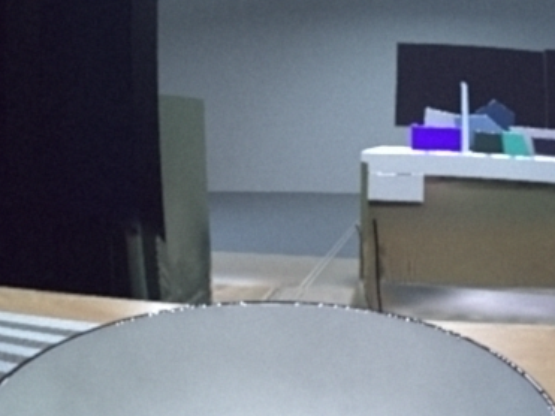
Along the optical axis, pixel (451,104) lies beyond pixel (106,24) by 27cm.
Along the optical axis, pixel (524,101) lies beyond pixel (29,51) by 30cm.
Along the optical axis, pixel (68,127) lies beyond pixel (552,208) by 22cm.
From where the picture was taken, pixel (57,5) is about 145cm away.
